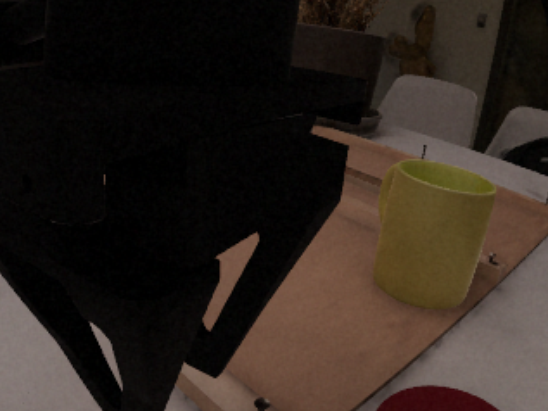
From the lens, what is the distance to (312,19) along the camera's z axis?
2.885ft

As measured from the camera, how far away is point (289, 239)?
124 millimetres

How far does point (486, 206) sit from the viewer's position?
0.302 m

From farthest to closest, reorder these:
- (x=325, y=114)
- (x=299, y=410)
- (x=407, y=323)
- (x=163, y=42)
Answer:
1. (x=407, y=323)
2. (x=299, y=410)
3. (x=325, y=114)
4. (x=163, y=42)

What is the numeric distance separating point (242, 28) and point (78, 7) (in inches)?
1.19

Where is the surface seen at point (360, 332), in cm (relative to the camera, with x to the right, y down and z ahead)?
(5.6, 8.3, 29.5)

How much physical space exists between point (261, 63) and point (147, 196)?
1.33 inches

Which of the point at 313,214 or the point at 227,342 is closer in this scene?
the point at 313,214

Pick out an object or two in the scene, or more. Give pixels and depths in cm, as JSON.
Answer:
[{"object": "yellow green mug", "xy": [431, 228], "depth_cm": 30.5}, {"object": "plant pot", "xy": [324, 47], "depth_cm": 82.8}]

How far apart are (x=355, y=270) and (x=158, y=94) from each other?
324 mm

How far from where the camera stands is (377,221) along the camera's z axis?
0.454m

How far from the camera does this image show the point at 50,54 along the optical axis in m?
0.082

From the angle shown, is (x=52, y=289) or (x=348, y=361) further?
(x=348, y=361)

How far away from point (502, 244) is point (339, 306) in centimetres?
24.4

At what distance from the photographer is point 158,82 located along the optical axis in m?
0.078

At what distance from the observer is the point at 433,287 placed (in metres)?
0.318

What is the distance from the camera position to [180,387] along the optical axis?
0.231 meters

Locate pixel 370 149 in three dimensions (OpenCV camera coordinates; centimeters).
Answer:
(16.0, -9.5, 76.4)
